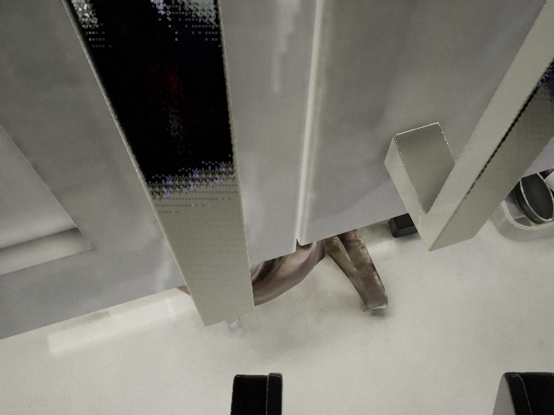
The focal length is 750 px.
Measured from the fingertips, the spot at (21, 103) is 7.7 centimeters away.
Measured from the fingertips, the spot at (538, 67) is 5.5 centimeters away.
